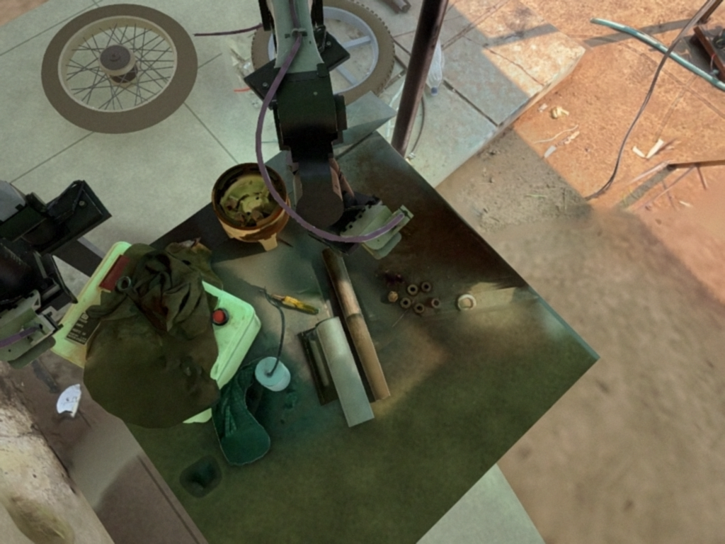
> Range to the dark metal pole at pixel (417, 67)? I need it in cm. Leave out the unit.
91.7
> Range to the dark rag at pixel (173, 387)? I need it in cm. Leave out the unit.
79.6
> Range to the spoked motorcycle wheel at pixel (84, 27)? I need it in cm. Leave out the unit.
205.4
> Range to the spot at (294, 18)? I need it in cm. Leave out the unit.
61.6
